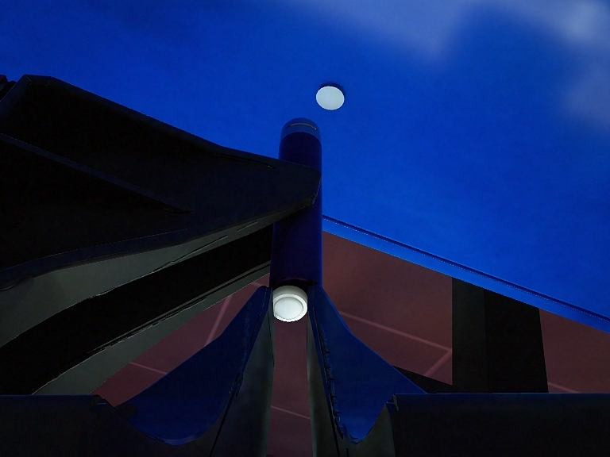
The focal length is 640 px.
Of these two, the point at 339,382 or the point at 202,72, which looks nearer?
the point at 339,382

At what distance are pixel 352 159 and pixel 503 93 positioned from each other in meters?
0.073

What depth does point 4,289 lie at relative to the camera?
0.406 ft

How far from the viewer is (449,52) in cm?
25.0

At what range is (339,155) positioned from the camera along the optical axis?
11.67 inches

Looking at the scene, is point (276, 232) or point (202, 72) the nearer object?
point (276, 232)

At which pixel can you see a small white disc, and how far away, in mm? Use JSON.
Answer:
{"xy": [330, 101], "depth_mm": 272}

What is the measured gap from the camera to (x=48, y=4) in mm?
262

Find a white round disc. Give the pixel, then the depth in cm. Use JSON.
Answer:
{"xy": [296, 308], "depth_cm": 14.9}

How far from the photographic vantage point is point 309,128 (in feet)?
0.610

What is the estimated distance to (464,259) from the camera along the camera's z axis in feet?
1.098

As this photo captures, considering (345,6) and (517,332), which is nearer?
(345,6)

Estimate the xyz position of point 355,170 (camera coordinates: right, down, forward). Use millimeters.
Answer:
(24, -27, 302)

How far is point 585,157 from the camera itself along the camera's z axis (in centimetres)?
27.6

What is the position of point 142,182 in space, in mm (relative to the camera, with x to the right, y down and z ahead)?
(-41, -12, 161)

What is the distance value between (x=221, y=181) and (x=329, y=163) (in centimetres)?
14.4

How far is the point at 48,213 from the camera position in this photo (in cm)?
15.3

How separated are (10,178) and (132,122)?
3.3 centimetres

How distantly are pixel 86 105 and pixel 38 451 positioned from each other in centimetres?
14.4
